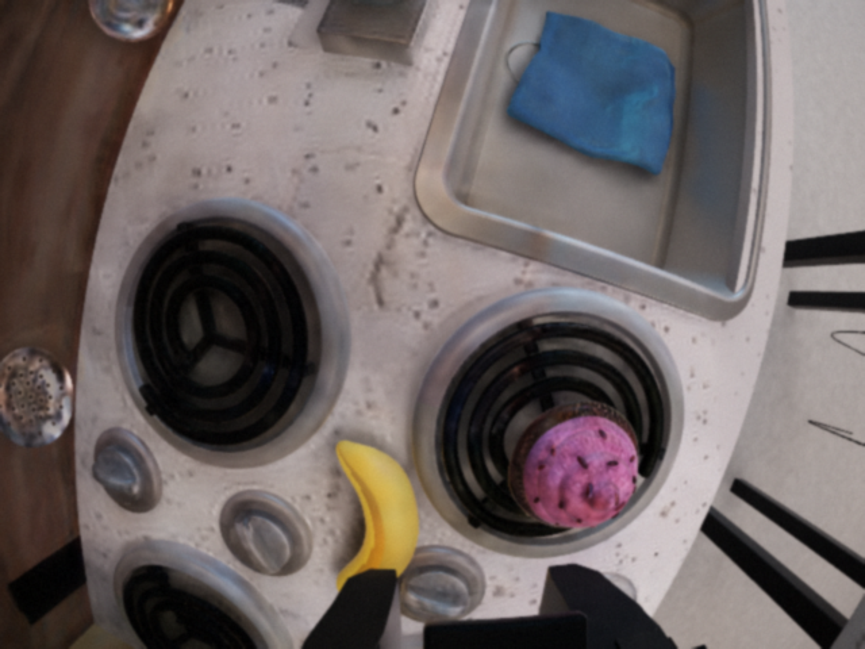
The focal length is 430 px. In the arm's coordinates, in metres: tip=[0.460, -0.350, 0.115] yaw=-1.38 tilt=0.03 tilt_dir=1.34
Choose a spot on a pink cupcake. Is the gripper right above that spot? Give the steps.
Pink cupcake: pixel (584, 487)
Spot straight below the gripper: (461, 482)
Error right in the image ≈ 0.037 m
Error up in the image ≈ 0.019 m
Image right, in the arm's axes = (cos(yaw), sin(yaw)) = (cos(-1.38), sin(-1.38)) = (0.190, -0.982)
Image up, in the arm's axes = (-sin(yaw), cos(yaw)) = (0.982, 0.190)
Move = error right × image right + error up × image up = 0.037 × (0.190, -0.982) + 0.019 × (0.982, 0.190) = (0.026, -0.033) m
Goal = tip + move = (0.460, -0.350) + (0.026, -0.033) = (0.486, -0.383) m
Length of the move = √(0.026² + (-0.033)²) = 0.042 m
Lined up (within 0.02 m)? 0.042 ≥ 0.02, so no
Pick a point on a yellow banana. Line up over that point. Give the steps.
Yellow banana: pixel (384, 536)
Spot straight below the gripper: (461, 482)
Error right in the image ≈ -0.033 m
Error up in the image ≈ -0.024 m
Image right, in the arm's axes = (cos(yaw), sin(yaw)) = (cos(-1.38), sin(-1.38)) = (0.190, -0.982)
Image up, in the arm's axes = (-sin(yaw), cos(yaw)) = (0.982, 0.190)
Move = error right × image right + error up × image up = -0.033 × (0.190, -0.982) + (-0.024) × (0.982, 0.190) = (-0.030, 0.028) m
Goal = tip + move = (0.460, -0.350) + (-0.030, 0.028) = (0.430, -0.322) m
Length of the move = √((-0.030)² + 0.028²) = 0.041 m
Lined up before moving (within 0.02 m)? 0.041 ≥ 0.02, so no
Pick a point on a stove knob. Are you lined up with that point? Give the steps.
Stove knob: pixel (256, 526)
Spot straight below the gripper: (461, 482)
Error right in the image ≈ -0.103 m
Error up in the image ≈ -0.035 m
Image right, in the arm's axes = (cos(yaw), sin(yaw)) = (cos(-1.38), sin(-1.38)) = (0.190, -0.982)
Image up, in the arm's axes = (-sin(yaw), cos(yaw)) = (0.982, 0.190)
Move = error right × image right + error up × image up = -0.103 × (0.190, -0.982) + (-0.035) × (0.982, 0.190) = (-0.054, 0.094) m
Goal = tip + move = (0.460, -0.350) + (-0.054, 0.094) = (0.406, -0.256) m
Length of the move = √((-0.054)² + 0.094²) = 0.108 m
Lined up (within 0.02 m)? 0.108 ≥ 0.02, so no
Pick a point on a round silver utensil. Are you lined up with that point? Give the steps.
Round silver utensil: pixel (42, 367)
Spot straight below the gripper: (461, 482)
Error right in the image ≈ -0.216 m
Error up in the image ≈ 0.048 m
Image right, in the arm's axes = (cos(yaw), sin(yaw)) = (cos(-1.38), sin(-1.38)) = (0.190, -0.982)
Image up, in the arm's axes = (-sin(yaw), cos(yaw)) = (0.982, 0.190)
Move = error right × image right + error up × image up = -0.216 × (0.190, -0.982) + 0.048 × (0.982, 0.190) = (0.006, 0.221) m
Goal = tip + move = (0.460, -0.350) + (0.006, 0.221) = (0.466, -0.129) m
Length of the move = √(0.006² + 0.221²) = 0.221 m
Lined up (within 0.02 m)? 0.221 ≥ 0.02, so no
